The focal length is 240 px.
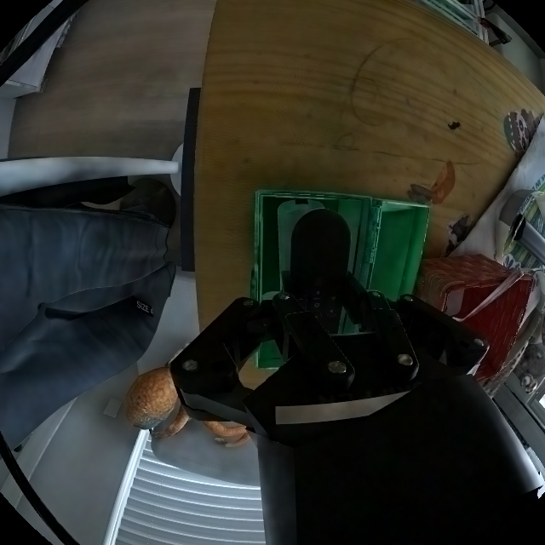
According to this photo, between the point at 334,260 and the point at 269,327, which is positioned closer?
the point at 269,327

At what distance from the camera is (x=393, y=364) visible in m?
0.068

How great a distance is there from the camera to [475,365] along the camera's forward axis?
7.5cm

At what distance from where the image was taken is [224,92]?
0.530 feet

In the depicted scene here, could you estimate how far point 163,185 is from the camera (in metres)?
1.028

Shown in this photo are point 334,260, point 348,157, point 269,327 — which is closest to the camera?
point 269,327

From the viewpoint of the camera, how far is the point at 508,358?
291mm

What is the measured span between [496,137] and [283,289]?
1.043 ft

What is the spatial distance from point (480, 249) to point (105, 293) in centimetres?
49.3

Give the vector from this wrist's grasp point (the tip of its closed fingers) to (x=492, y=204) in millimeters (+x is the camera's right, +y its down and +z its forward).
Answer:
(232, -88, 24)

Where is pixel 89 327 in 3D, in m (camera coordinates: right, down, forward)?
(-0.260, 0.078, 0.268)

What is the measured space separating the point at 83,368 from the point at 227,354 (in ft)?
0.944

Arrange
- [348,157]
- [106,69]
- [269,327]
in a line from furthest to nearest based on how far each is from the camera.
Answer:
[106,69] > [348,157] > [269,327]

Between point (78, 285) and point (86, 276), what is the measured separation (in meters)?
0.017

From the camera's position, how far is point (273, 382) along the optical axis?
0.240 ft

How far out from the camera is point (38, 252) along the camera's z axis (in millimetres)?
129

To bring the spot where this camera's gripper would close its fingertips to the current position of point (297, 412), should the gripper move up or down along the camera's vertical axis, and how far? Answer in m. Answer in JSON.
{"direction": "down", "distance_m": 0.031}

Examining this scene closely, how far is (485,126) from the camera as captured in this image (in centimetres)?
16.4

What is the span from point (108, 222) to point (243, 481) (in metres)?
1.006

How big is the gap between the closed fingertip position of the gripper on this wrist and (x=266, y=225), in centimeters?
6.7

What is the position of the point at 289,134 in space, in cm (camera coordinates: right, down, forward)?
(1.5, -11.5, 17.8)

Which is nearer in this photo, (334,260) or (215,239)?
(334,260)

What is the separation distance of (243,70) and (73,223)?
0.204m

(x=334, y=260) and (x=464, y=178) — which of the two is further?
(x=464, y=178)

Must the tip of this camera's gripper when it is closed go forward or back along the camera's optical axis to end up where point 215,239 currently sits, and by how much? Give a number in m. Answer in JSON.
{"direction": "forward", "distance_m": 0.040}

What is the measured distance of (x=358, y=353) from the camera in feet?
0.274

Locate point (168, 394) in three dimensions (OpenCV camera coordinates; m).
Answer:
(-0.353, 0.414, 0.691)
